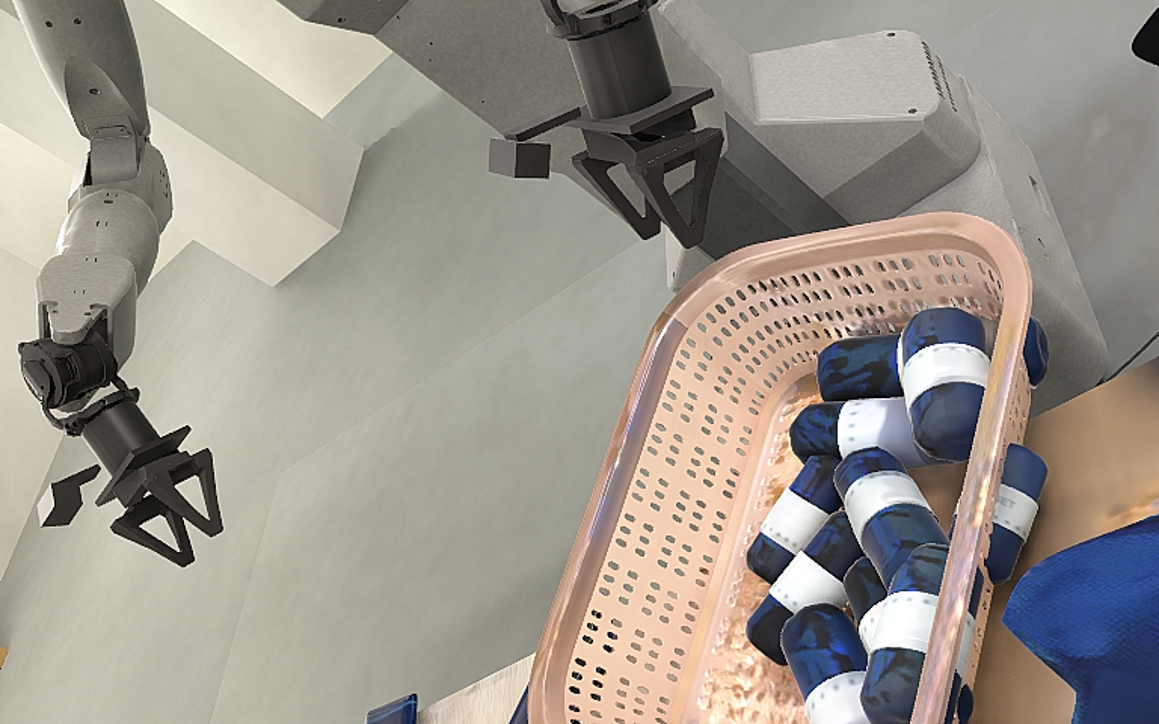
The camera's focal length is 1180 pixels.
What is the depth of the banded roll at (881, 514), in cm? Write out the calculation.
Actual size: about 4.5 cm
Edges: (854, 531), (920, 491)
Size in pixels = sqrt((920 - 854)^2 + (531 - 491)^2) = 77 px
Distance = focal length * actual size / size in pixels = 1180 * 4.5 / 77 = 69.0 cm
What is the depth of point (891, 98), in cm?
157.5
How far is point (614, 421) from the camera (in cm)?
236.2
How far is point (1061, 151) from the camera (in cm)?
183.2
